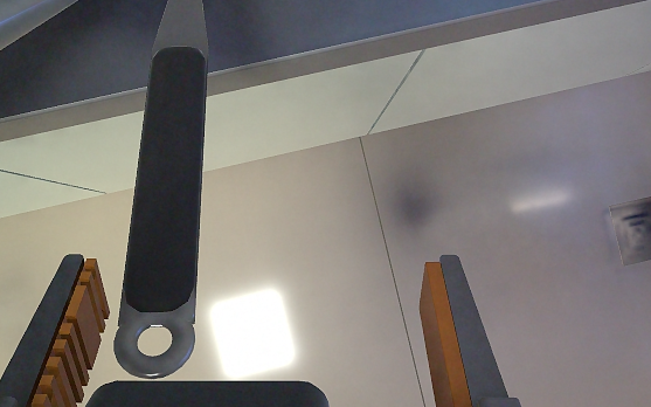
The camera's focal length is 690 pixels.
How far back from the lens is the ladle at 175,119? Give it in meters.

Estimated at 0.225 m.

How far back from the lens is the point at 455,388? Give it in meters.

Estimated at 0.118 m.

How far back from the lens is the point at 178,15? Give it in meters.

Estimated at 0.264 m.

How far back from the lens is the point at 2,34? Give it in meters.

Estimated at 0.261 m.

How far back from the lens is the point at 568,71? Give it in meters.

Estimated at 0.855 m.

